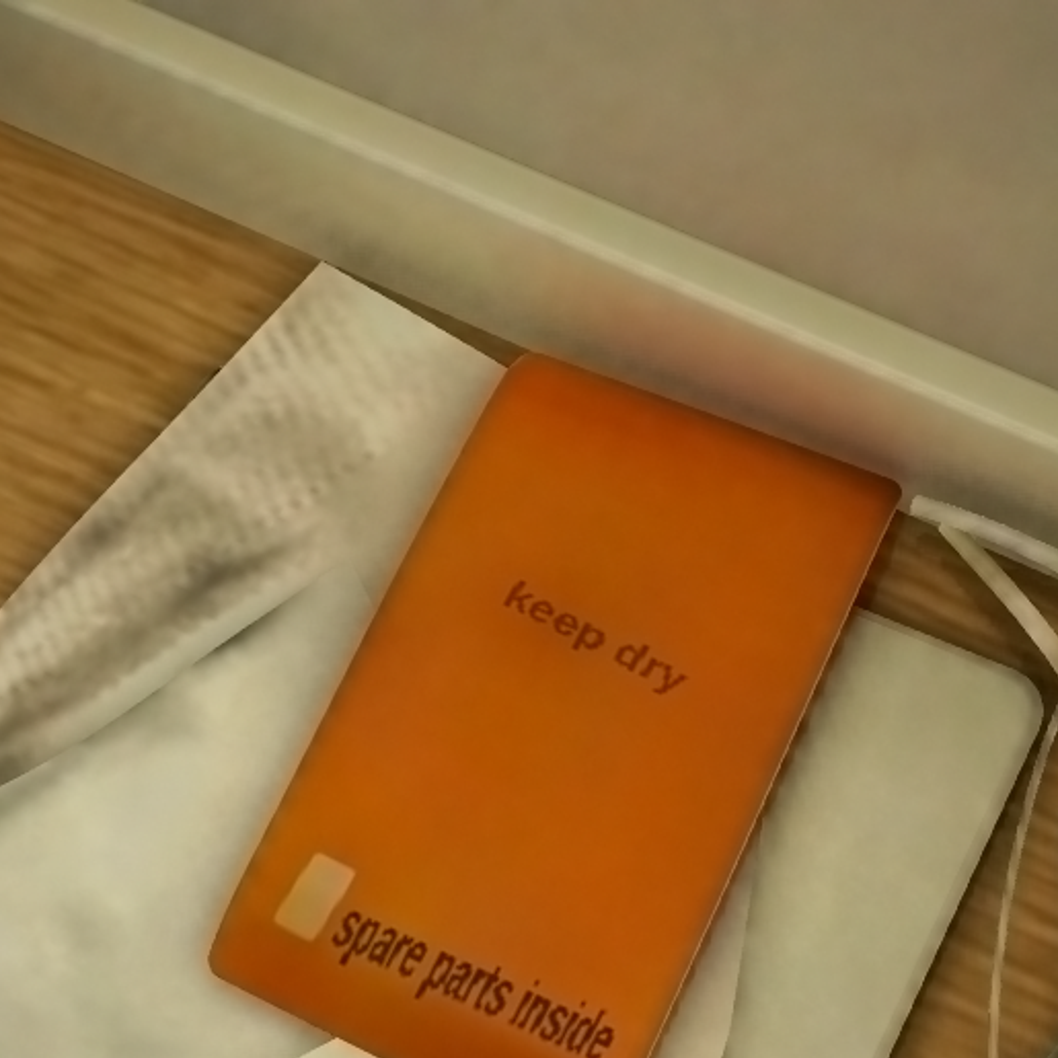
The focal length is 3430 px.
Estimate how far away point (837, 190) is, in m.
0.722
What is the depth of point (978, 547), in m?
0.766
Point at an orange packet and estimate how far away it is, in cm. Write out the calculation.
Position in the image: (611, 541)
Edges: (357, 648), (753, 827)
Span in the image = sqrt((753 - 357)^2 + (827 - 648)^2) = 435 px
True span: about 9.6 cm
Distance from the camera = focal length * true span / span in the image = 3430 * 9.6 / 435 = 75.7 cm
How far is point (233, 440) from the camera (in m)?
0.797
